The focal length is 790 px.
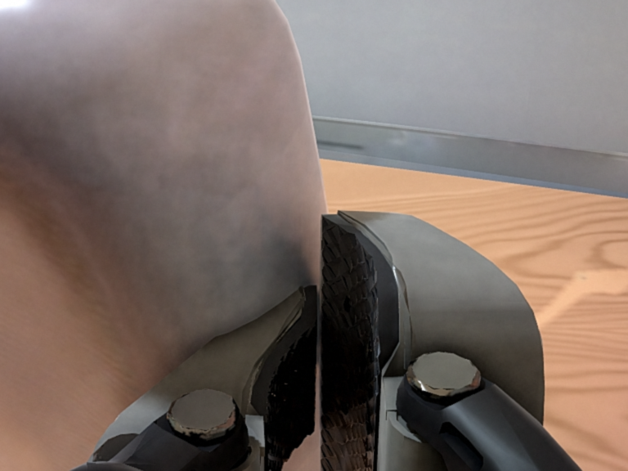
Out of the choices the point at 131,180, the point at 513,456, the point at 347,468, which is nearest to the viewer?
the point at 513,456

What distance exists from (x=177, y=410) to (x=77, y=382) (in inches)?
2.22

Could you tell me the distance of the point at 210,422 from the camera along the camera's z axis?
0.086 metres

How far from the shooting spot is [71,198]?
9.6 centimetres

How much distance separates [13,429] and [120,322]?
0.261 ft

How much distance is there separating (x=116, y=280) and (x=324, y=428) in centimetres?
4.3

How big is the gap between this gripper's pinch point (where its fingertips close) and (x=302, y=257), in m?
0.020

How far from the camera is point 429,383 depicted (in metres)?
0.084

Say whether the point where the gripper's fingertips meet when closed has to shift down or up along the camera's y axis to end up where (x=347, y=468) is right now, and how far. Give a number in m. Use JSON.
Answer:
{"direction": "down", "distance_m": 0.024}

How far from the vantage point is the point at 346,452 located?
12.2 cm

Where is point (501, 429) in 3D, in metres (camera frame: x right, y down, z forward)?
(0.018, 0.019, 0.077)

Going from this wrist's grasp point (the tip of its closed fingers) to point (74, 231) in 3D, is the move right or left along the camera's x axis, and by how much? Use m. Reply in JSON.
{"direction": "left", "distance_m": 0.031}

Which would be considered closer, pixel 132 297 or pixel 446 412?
pixel 446 412

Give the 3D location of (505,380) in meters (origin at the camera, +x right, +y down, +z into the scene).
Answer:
(0.023, 0.018, 0.096)

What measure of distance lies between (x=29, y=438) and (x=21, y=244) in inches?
3.06

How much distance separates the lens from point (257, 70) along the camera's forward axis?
0.338ft

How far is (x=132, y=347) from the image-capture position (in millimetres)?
115

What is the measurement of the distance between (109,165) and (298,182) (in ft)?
0.109

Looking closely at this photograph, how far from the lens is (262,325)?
0.118m

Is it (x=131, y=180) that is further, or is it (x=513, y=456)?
(x=131, y=180)

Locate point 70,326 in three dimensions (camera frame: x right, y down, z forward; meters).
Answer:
(-0.037, 0.014, 0.122)

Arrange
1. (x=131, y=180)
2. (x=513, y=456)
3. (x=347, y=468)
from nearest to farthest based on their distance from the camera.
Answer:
(x=513, y=456)
(x=131, y=180)
(x=347, y=468)

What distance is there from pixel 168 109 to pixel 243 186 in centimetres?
1.6

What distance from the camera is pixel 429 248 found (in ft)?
0.332

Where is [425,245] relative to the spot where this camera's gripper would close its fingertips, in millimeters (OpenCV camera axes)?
(14, -11, -41)

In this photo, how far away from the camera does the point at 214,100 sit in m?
0.098

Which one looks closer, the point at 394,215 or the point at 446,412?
the point at 446,412
